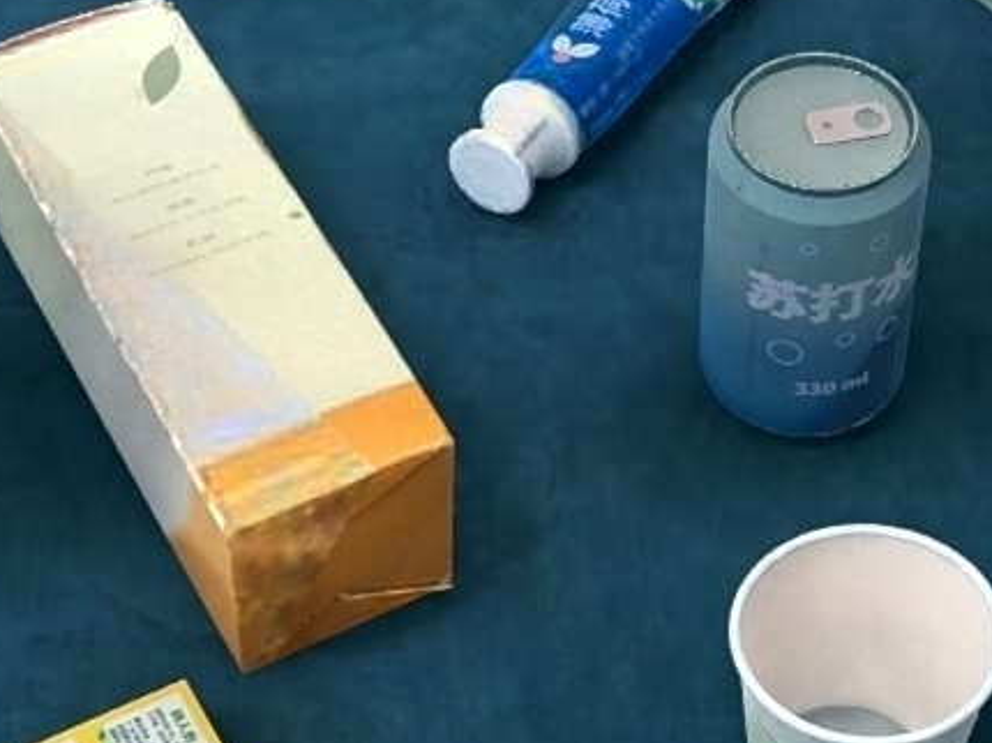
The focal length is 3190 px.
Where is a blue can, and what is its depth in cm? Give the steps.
Position in the image: (815, 238)
Opposite edges: (804, 435), (825, 53)
Apparent size = sqrt((825 - 804)^2 + (435 - 53)^2) = 383 px
True size ≈ 12.1 cm
Depth = focal length * true size / apparent size = 3190 * 12.1 / 383 = 100.8 cm
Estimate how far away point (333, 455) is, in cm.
91.3
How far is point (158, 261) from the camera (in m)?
0.959
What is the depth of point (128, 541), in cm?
98.3
